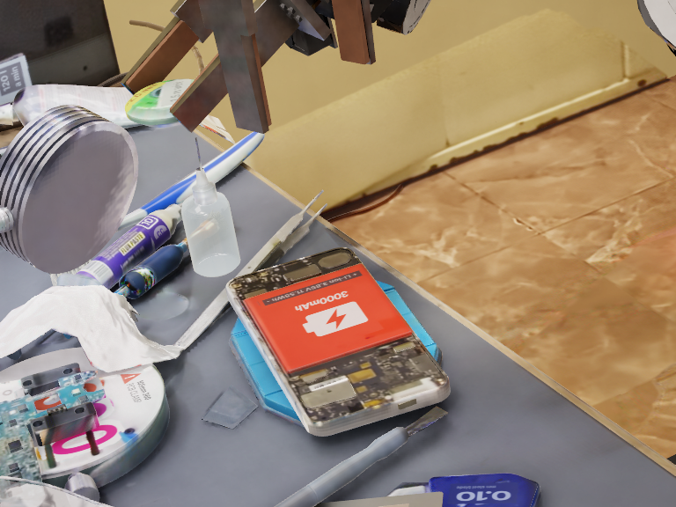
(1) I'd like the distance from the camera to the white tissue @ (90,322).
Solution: 30.6 inches
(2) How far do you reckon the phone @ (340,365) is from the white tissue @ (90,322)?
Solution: 5.0 inches
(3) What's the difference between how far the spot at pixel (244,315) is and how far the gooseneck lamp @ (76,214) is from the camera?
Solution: 7.7 inches
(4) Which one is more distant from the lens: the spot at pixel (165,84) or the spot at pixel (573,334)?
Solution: the spot at pixel (573,334)
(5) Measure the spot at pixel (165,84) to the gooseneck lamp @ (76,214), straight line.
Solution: 9.4 inches
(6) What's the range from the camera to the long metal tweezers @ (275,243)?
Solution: 34.8 inches
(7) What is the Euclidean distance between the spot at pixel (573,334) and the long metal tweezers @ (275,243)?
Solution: 48.8 inches
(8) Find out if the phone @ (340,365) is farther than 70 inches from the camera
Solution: no
